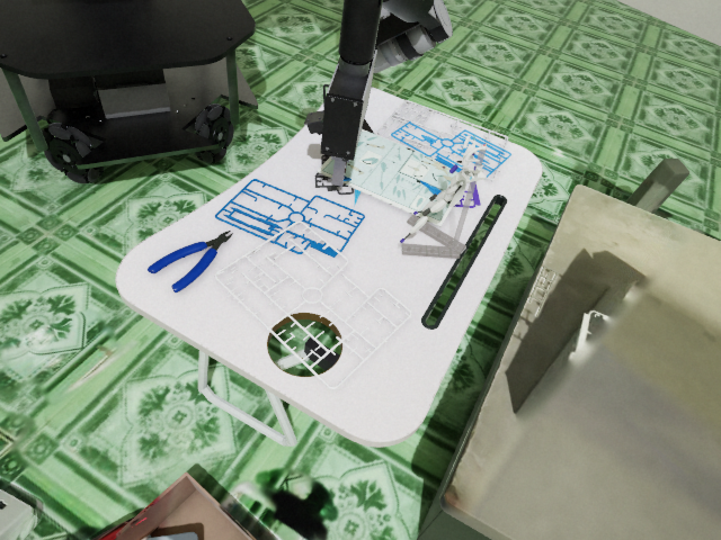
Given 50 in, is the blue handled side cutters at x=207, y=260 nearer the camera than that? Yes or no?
yes
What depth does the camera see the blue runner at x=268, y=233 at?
Approximately 27.4 in.
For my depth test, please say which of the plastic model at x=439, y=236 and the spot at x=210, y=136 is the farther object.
That would be the spot at x=210, y=136.
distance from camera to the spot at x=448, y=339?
I'd say 24.5 in.
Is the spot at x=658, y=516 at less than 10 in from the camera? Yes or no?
no
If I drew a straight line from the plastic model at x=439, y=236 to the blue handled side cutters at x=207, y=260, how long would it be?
I get 12.7 in.
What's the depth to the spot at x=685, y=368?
Roughly 26.8 in from the viewpoint.
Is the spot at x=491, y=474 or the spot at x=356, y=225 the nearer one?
The spot at x=491, y=474 sits closer.
